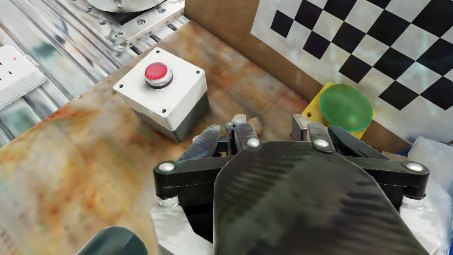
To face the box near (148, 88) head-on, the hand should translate 13cm left and 2cm up.
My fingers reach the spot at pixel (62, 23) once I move 36cm left, 11cm up and 22cm forward.
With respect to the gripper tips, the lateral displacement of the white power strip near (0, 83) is 35cm left.
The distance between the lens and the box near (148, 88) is 24cm.
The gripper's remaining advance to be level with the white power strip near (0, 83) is 9cm.
